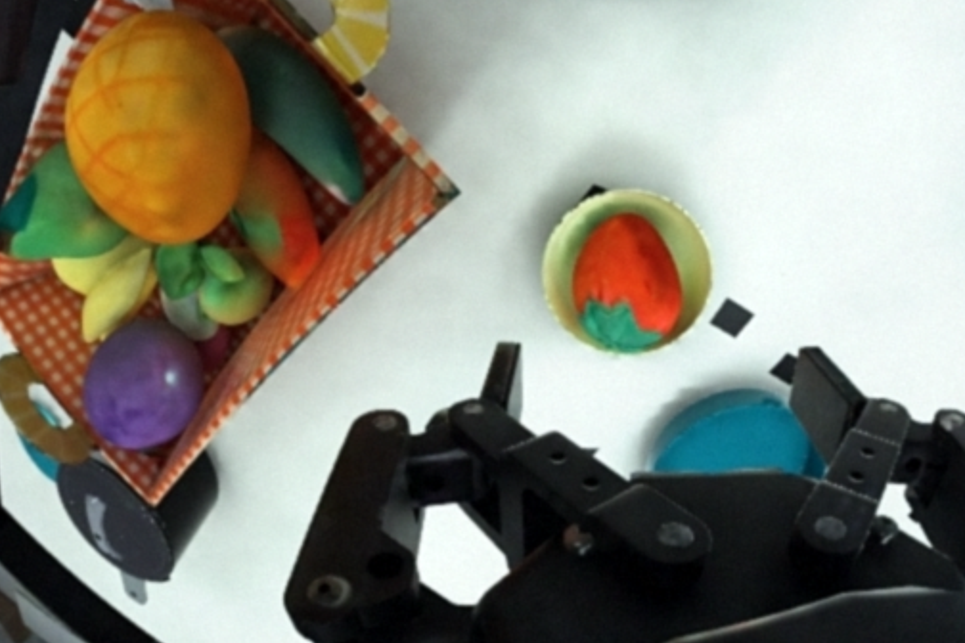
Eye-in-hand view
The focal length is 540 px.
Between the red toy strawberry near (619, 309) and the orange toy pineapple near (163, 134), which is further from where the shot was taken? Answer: red toy strawberry
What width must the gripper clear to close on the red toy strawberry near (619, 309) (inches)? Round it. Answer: 2
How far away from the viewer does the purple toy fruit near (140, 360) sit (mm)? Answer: 219
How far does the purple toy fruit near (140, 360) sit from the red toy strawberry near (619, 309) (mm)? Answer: 235
